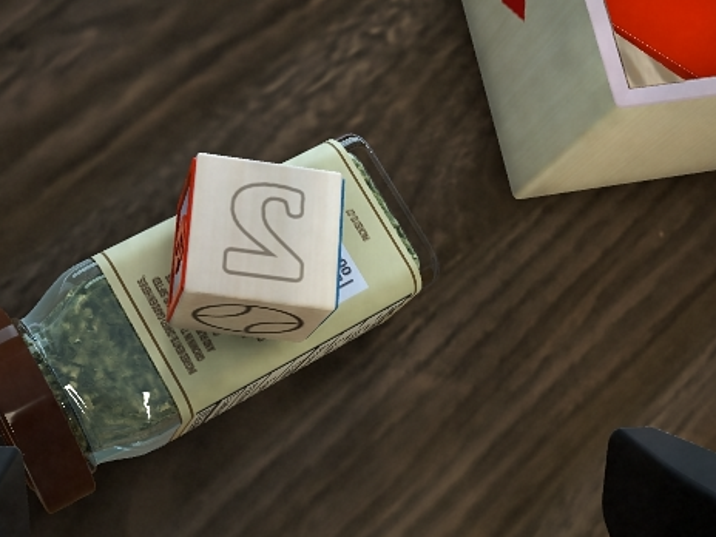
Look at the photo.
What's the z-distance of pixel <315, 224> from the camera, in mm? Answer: Roughly 214 millimetres
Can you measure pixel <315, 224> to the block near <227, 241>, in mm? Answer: Roughly 18 millimetres
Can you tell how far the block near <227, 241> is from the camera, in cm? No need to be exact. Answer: Roughly 21 centimetres
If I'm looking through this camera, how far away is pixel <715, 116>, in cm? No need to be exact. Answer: Roughly 28 centimetres
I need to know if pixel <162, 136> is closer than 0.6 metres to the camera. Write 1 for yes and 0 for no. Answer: 1
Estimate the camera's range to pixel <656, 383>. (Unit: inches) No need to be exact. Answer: Roughly 12 inches
